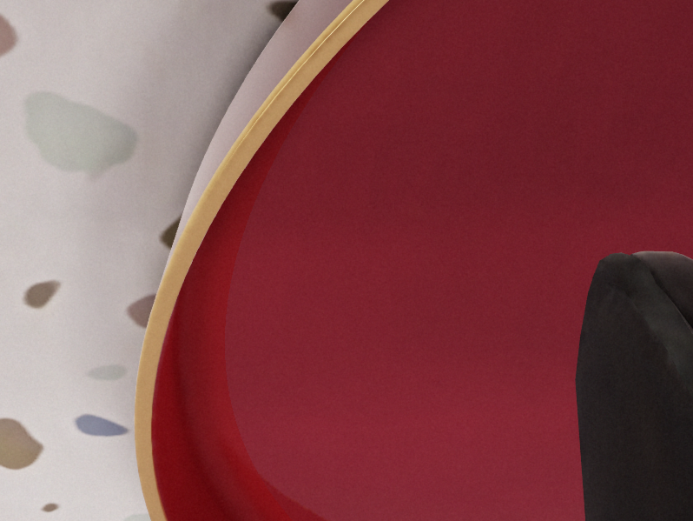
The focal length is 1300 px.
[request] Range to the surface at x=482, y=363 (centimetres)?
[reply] 25cm from the camera.
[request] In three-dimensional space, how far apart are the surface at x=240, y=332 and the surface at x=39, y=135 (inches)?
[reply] Close to 2in.
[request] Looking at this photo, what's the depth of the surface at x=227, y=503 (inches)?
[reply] I'd say 11in.
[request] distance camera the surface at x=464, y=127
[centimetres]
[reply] Approximately 21cm.
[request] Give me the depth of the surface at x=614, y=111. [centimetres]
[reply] I'd say 21cm.
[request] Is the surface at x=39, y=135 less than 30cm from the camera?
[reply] yes
